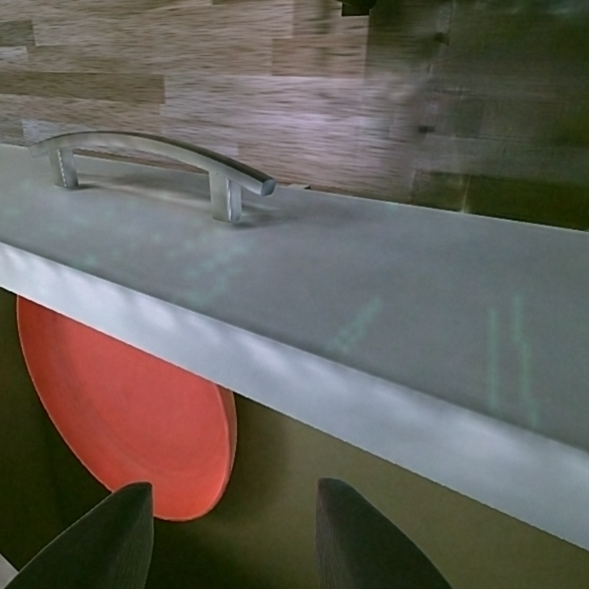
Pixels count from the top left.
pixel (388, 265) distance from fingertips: 0.09 metres.
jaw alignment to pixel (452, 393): 0.04 metres right and 0.02 metres up.
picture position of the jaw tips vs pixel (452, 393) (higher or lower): Lower.
